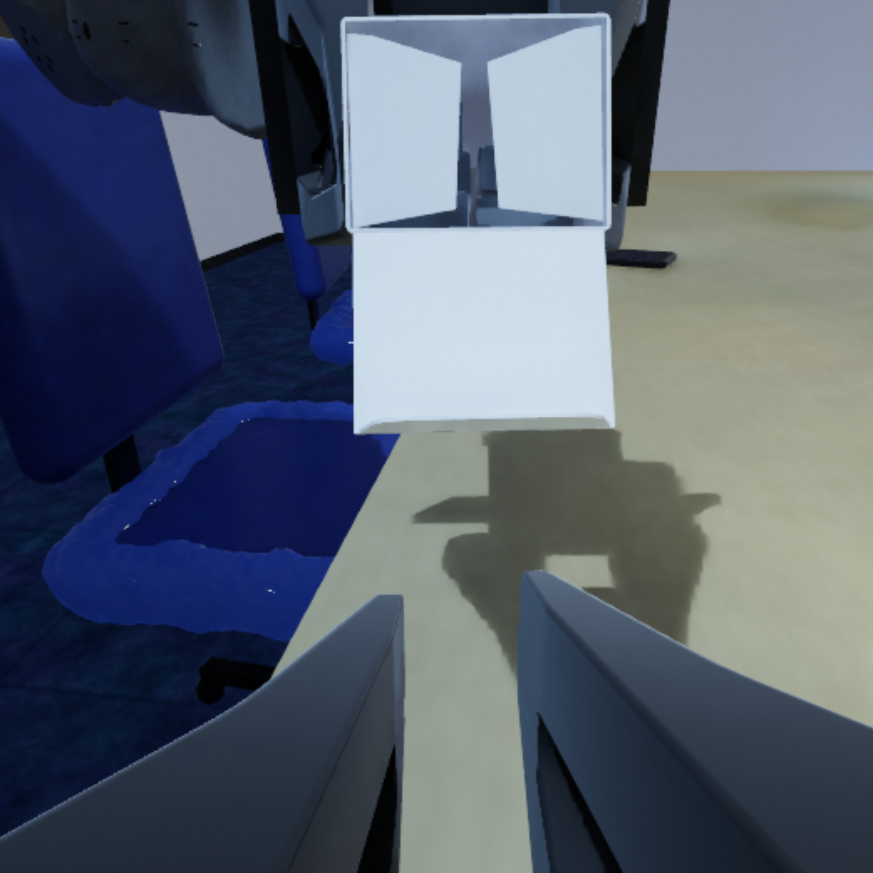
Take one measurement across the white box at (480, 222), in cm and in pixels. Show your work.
Actual size: about 3.1 cm
Edge pixels: (345, 226), (611, 219)
Size in the image = sqrt((611 - 345)^2 + (226 - 219)^2) = 266 px
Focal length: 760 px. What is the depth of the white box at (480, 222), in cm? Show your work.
Depth = focal length * actual size / size in the image = 760 * 3.1 / 266 = 8.9 cm
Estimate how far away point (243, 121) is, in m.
0.36
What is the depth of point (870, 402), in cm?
43.3
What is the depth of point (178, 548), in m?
0.82
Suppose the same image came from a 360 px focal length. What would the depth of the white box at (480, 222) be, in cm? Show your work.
Depth = focal length * actual size / size in the image = 360 * 3.1 / 266 = 4.2 cm
